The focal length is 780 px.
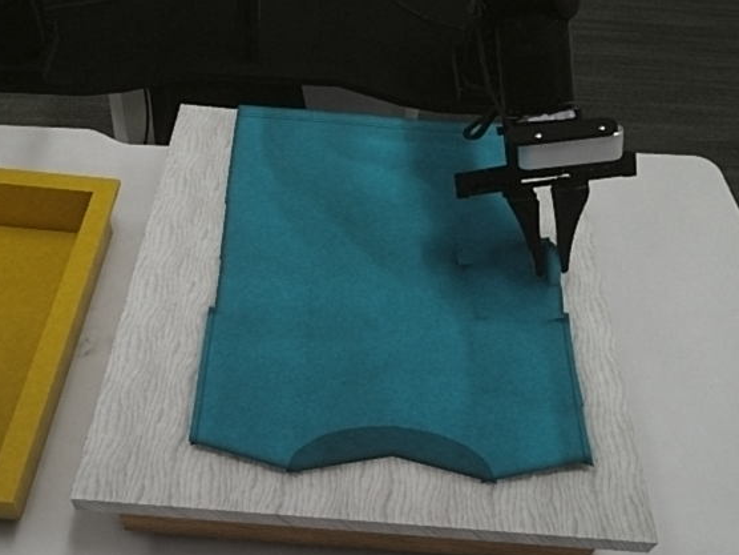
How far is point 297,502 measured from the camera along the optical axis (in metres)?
0.569

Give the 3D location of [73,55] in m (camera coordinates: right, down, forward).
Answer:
(-0.391, -0.293, 1.026)

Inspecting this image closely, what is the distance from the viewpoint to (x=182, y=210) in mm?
741

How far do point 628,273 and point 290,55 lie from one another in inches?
20.95

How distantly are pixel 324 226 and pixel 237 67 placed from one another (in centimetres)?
40.6

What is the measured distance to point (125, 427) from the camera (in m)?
0.592

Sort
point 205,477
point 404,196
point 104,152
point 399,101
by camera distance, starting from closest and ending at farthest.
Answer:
point 205,477 → point 404,196 → point 104,152 → point 399,101

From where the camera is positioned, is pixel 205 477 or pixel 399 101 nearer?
pixel 205 477

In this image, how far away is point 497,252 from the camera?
718 mm

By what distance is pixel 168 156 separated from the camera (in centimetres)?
78.7

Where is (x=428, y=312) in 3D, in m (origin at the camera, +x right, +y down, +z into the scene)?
(0.052, 0.030, 0.688)

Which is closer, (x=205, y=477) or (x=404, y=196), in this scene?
(x=205, y=477)

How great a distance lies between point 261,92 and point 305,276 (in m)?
0.548

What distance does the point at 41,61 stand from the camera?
0.967 meters

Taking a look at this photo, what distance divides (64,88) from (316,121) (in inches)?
14.46

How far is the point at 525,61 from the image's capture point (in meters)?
0.606

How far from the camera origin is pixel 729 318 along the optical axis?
2.854 feet
